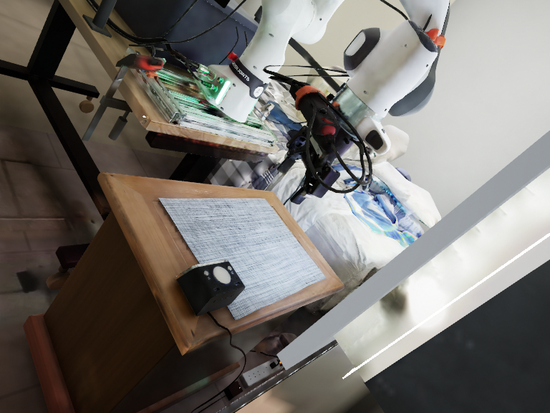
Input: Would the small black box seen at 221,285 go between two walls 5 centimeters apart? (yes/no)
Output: no
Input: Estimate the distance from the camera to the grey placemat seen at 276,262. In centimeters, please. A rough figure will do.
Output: 96 centimeters
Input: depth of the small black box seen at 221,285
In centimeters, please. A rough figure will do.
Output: 65 centimeters
